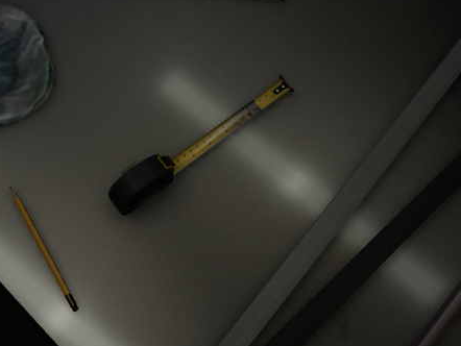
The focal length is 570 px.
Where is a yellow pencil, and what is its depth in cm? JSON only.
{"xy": [70, 300], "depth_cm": 62.8}
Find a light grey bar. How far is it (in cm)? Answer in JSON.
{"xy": [263, 303], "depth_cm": 63.5}
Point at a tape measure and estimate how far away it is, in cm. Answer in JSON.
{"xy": [155, 169], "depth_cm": 61.9}
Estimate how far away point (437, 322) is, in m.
0.64
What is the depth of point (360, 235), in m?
0.68
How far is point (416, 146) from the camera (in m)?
0.72
